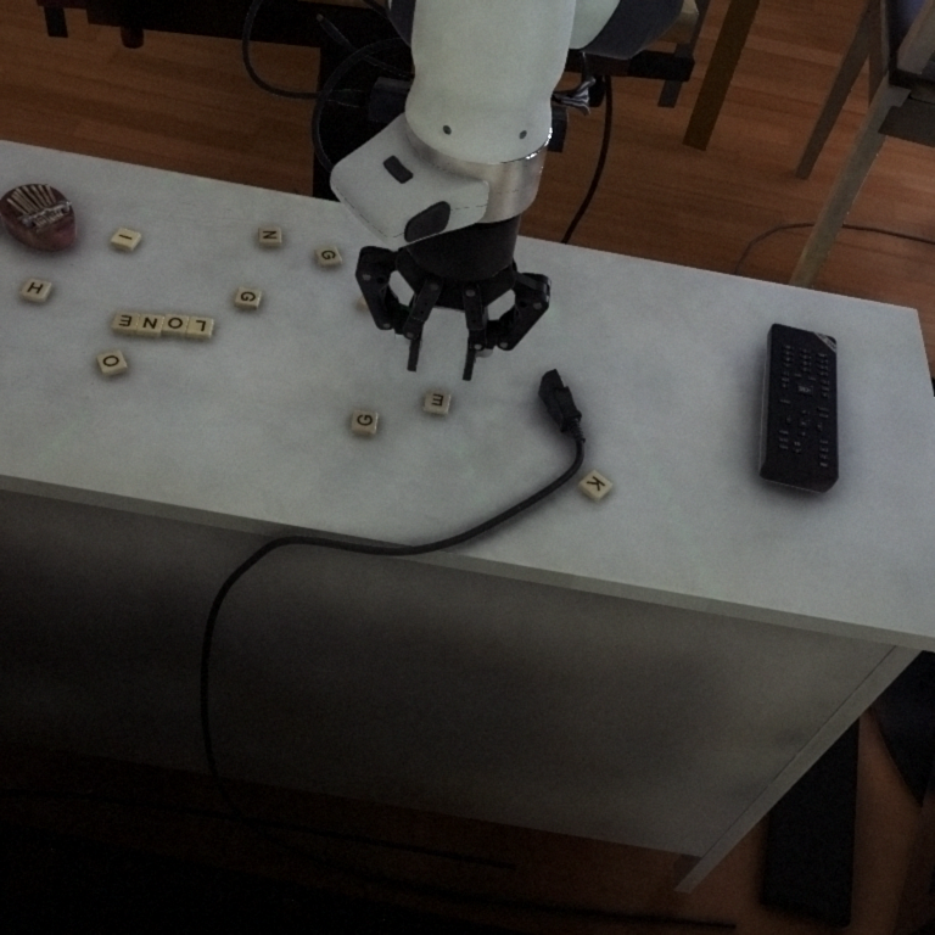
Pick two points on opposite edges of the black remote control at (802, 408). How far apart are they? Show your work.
Physical size ≈ 6.0 cm
Edge pixels: (762, 406), (837, 410)
Apparent size = √((837 − 762)² + (410 − 406)²) = 75 px
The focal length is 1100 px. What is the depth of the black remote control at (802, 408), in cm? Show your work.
Distance = focal length × physical size / apparent size = 1100 × 6.0 / 75 = 88.0 cm
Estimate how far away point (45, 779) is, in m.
1.260
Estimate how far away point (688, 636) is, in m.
0.844
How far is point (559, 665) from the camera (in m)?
0.903
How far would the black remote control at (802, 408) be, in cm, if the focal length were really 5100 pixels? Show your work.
Distance = focal length × physical size / apparent size = 5100 × 6.0 / 75 = 408.0 cm
